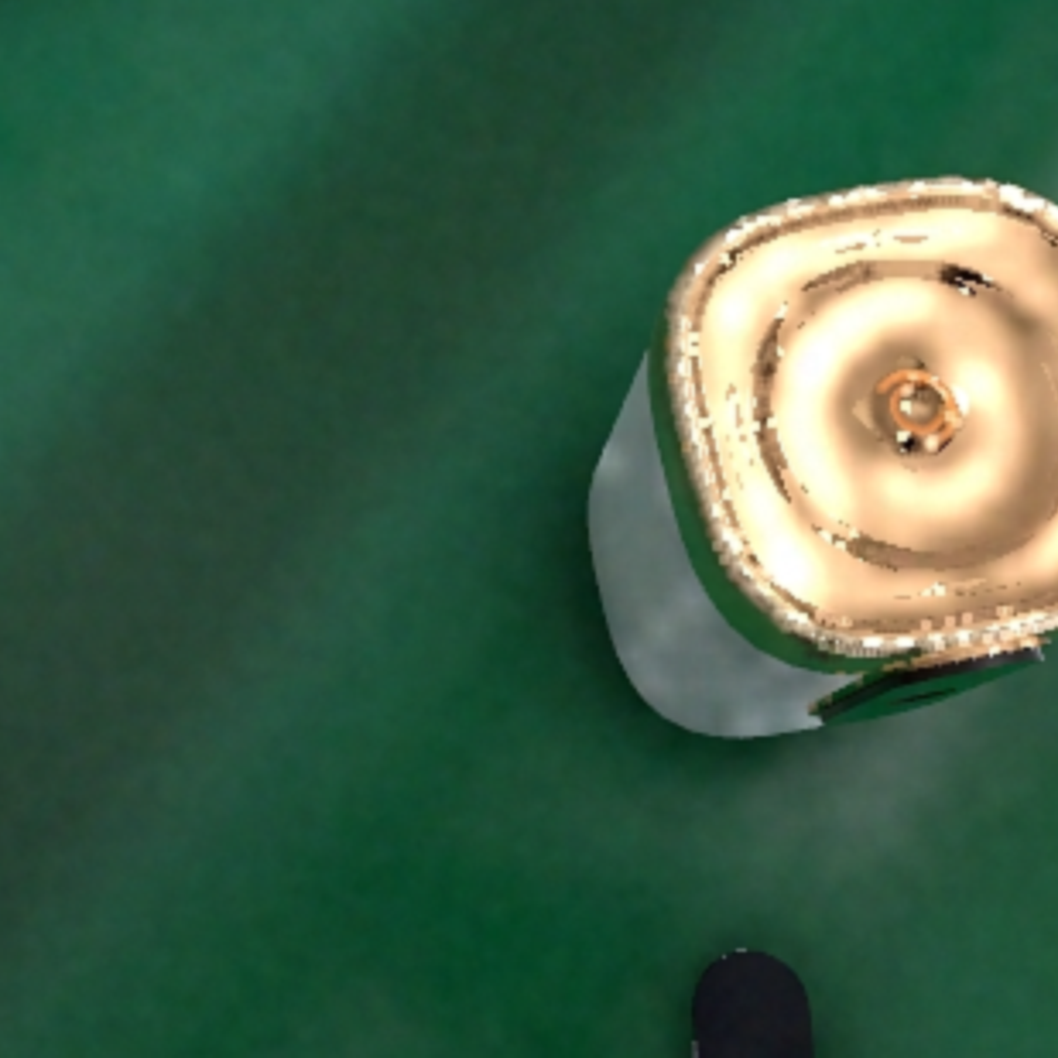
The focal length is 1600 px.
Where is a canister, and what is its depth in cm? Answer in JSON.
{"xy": [881, 477], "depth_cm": 16.1}
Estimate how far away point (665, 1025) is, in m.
0.214
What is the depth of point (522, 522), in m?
0.233
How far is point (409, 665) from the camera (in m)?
0.227
